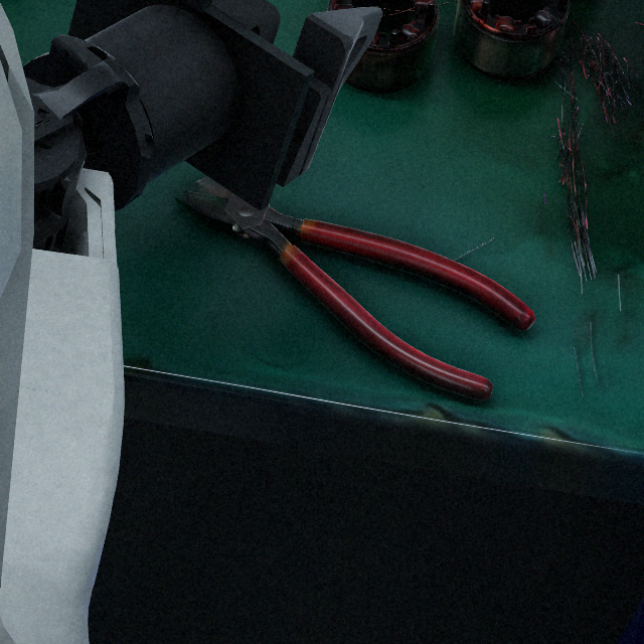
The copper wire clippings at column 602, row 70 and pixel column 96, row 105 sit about 30.6 centimeters from each other.
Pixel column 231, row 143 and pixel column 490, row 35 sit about 18.2 centimeters from each other.
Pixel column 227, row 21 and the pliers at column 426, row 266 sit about 16.4 centimeters from each other.
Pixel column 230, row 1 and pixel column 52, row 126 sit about 12.4 centimeters from each other.
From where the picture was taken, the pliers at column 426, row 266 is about 97.6 centimeters away.
